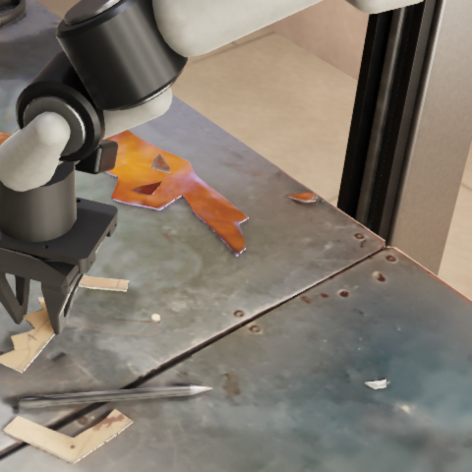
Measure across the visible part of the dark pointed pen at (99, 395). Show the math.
True size ≈ 14.2 cm
Endpoints: (17, 402), (212, 387)
Size in pixels = √((212 − 17)² + (402 − 387)²) = 196 px
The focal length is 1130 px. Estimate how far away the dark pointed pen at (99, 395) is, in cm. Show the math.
Distance from the camera = focal length × true size ÷ size in pixels = 1130 × 14.2 ÷ 196 = 81.9 cm
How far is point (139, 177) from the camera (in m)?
1.033
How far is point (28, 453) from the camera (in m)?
0.780
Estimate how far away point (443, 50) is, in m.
1.218
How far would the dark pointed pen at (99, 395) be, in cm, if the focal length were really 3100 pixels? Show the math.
Distance from the camera = focal length × true size ÷ size in pixels = 3100 × 14.2 ÷ 196 = 224.6 cm
